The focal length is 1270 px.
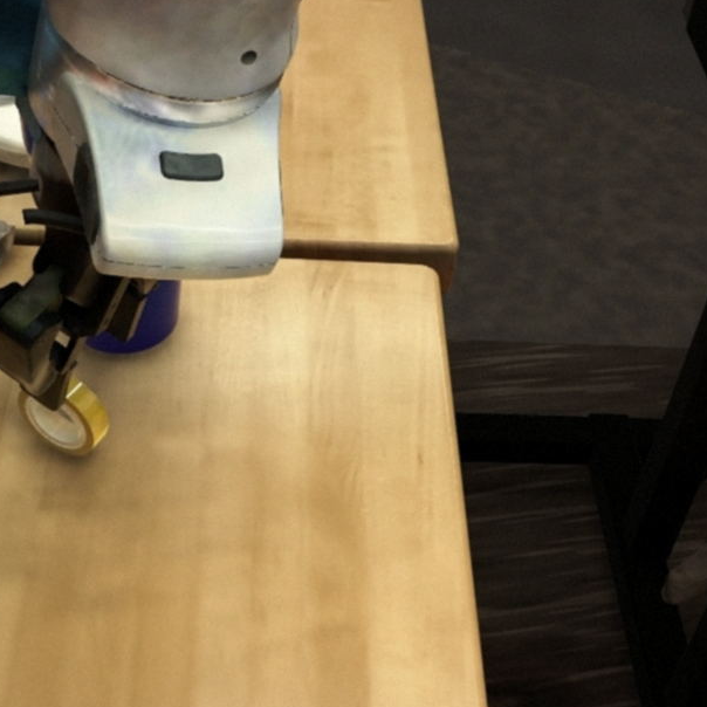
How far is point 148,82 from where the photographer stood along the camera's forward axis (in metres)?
0.411

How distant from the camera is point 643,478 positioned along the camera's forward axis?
1626 mm

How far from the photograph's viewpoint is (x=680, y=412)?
149.6 centimetres

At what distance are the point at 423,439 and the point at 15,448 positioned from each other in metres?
0.212

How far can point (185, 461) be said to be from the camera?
0.651 metres

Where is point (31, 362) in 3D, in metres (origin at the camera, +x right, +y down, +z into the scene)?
(-0.128, 0.003, 0.505)

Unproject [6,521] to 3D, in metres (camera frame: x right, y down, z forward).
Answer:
(-0.168, 0.081, 0.615)

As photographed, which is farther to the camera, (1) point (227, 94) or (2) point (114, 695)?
(2) point (114, 695)

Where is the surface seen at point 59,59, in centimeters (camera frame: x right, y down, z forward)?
(-9.8, -9.8, 42.3)

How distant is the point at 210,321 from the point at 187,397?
0.202 feet

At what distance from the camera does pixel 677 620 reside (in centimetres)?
160.3

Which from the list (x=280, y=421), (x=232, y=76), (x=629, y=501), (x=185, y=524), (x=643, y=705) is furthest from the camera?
(x=629, y=501)

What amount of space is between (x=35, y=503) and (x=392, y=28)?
1.697 feet

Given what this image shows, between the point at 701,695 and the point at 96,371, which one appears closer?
the point at 96,371

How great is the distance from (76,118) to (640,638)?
131.9 centimetres

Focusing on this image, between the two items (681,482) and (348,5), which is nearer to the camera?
(348,5)

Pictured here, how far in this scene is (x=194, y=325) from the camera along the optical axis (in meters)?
0.724

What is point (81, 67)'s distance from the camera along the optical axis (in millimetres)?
416

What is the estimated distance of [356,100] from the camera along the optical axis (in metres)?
0.904

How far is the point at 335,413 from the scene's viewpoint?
2.243 ft

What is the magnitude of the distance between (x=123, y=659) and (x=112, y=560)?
5.5 cm

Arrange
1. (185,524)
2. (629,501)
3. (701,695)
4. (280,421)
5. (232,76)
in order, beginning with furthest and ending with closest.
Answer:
1. (629,501)
2. (701,695)
3. (280,421)
4. (185,524)
5. (232,76)

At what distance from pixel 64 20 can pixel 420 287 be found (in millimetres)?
384
